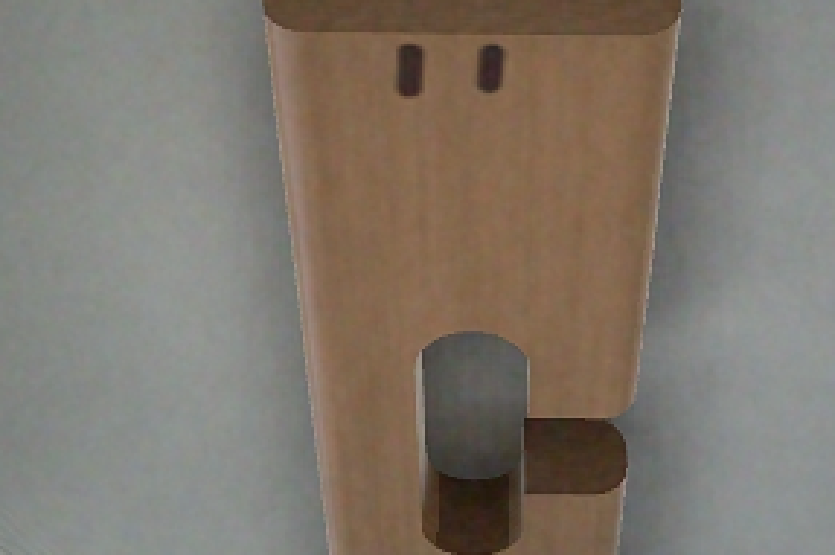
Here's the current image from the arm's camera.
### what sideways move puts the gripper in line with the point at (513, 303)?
right by 0.3 cm

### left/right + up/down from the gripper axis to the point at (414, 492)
left by 0.6 cm, down by 2.2 cm

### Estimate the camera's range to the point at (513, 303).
11.3 cm

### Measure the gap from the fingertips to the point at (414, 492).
4.2 cm

